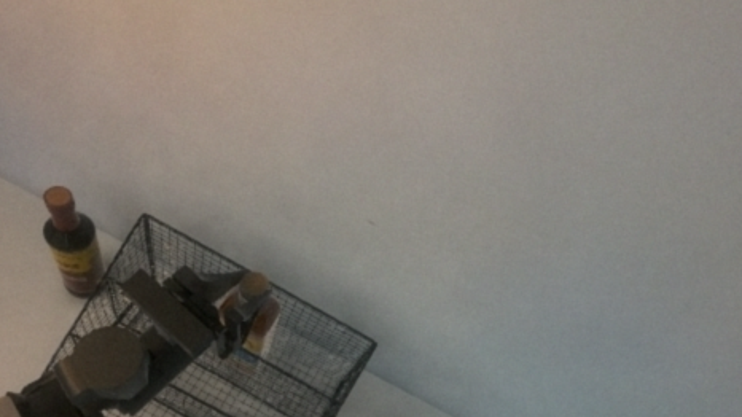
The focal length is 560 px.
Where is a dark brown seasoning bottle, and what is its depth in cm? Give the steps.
Location: (69, 234)
Endpoints: (55, 263), (98, 245)
Size in the image = √((98 - 55)² + (263 - 245)²) = 47 px
Actual size ≈ 6.6 cm
Depth = focal length · actual size / size in the image = 560 · 6.6 / 47 = 78.6 cm
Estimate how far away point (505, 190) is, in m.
0.551
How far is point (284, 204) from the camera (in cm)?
70.6
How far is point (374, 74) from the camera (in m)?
0.502
